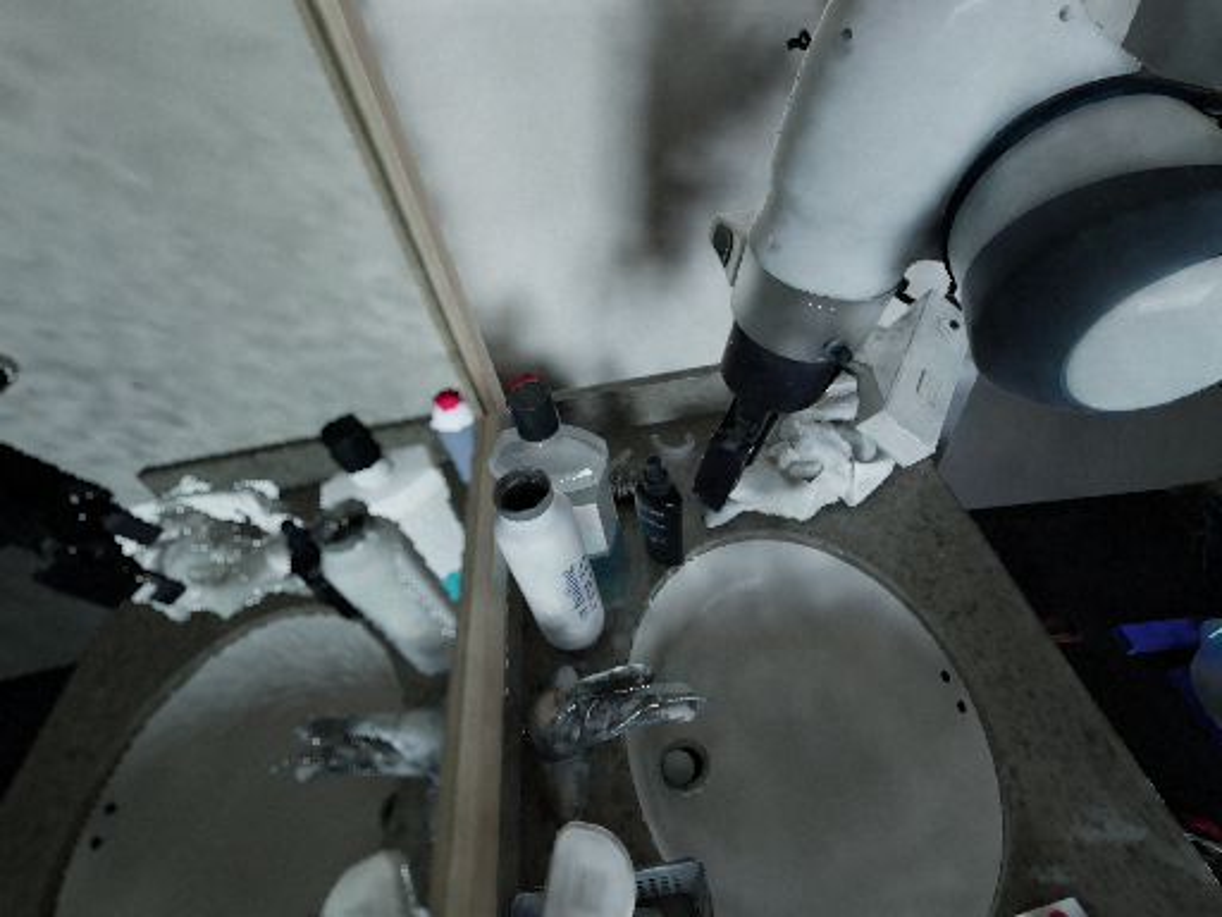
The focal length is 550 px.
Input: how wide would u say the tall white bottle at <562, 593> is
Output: Looks like 2.7 inches.
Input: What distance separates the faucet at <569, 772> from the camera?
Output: Roughly 20.9 inches.
